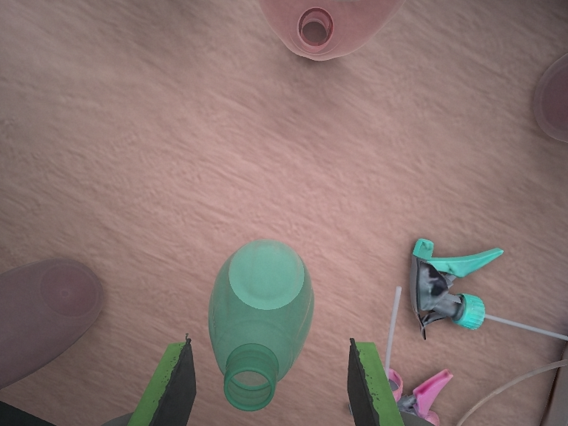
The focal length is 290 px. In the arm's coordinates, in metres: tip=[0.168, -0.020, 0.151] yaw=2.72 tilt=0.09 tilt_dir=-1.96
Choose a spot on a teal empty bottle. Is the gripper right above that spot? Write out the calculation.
Teal empty bottle: at (253, 328)
Where the gripper would land: (278, 257)
Error right in the picture: about -0.013 m
Error up in the picture: about -0.018 m
Picture right, in the arm's axes = (cos(yaw), sin(yaw)) = (cos(2.72), sin(2.72)) = (-0.912, 0.409)
Picture up, in the arm's axes = (-sin(yaw), cos(yaw)) = (-0.409, -0.912)
Move = error right * picture right + error up * picture up = -0.013 * (-0.912, 0.409) + (-0.018) * (-0.409, -0.912) = (0.019, 0.011) m
Goal = tip + move = (0.168, -0.020) + (0.019, 0.011) = (0.187, -0.009) m
Length of the move = sqrt(0.019^2 + 0.011^2) = 0.022 m
Lined up (within 0.02 m)? 0.022 >= 0.02, so no
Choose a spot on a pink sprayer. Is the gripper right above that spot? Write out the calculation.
Pink sprayer: at (410, 405)
Where the gripper would land: (278, 257)
Error right in the picture: about 0.130 m
Error up in the picture: about -0.170 m
Picture right, in the arm's axes = (cos(yaw), sin(yaw)) = (cos(2.72), sin(2.72)) = (-0.912, 0.409)
Picture up, in the arm's axes = (-sin(yaw), cos(yaw)) = (-0.409, -0.912)
Move = error right * picture right + error up * picture up = 0.130 * (-0.912, 0.409) + (-0.170) * (-0.409, -0.912) = (-0.049, 0.208) m
Goal = tip + move = (0.168, -0.020) + (-0.049, 0.208) = (0.119, 0.188) m
Length of the move = sqrt((-0.049)^2 + 0.208^2) = 0.214 m
Lined up (within 0.02 m)? 0.214 >= 0.02, so no
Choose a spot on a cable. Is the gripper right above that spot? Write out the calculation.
Cable: at (459, 424)
Where the gripper would land: (278, 257)
Error right in the picture: about 0.188 m
Error up in the picture: about -0.201 m
Picture right, in the arm's axes = (cos(yaw), sin(yaw)) = (cos(2.72), sin(2.72)) = (-0.912, 0.409)
Picture up, in the arm's axes = (-sin(yaw), cos(yaw)) = (-0.409, -0.912)
Move = error right * picture right + error up * picture up = 0.188 * (-0.912, 0.409) + (-0.201) * (-0.409, -0.912) = (-0.089, 0.260) m
Goal = tip + move = (0.168, -0.020) + (-0.089, 0.260) = (0.079, 0.240) m
Length of the move = sqrt((-0.089)^2 + 0.260^2) = 0.275 m
Lined up (within 0.02 m)? 0.275 >= 0.02, so no
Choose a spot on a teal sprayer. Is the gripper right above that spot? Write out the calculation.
Teal sprayer: at (430, 291)
Where the gripper would land: (278, 257)
Error right in the picture: about 0.137 m
Error up in the picture: about -0.046 m
Picture right, in the arm's axes = (cos(yaw), sin(yaw)) = (cos(2.72), sin(2.72)) = (-0.912, 0.409)
Picture up, in the arm's axes = (-sin(yaw), cos(yaw)) = (-0.409, -0.912)
Move = error right * picture right + error up * picture up = 0.137 * (-0.912, 0.409) + (-0.046) * (-0.409, -0.912) = (-0.106, 0.098) m
Goal = tip + move = (0.168, -0.020) + (-0.106, 0.098) = (0.062, 0.078) m
Length of the move = sqrt((-0.106)^2 + 0.098^2) = 0.144 m
Lined up (within 0.02 m)? 0.144 >= 0.02, so no
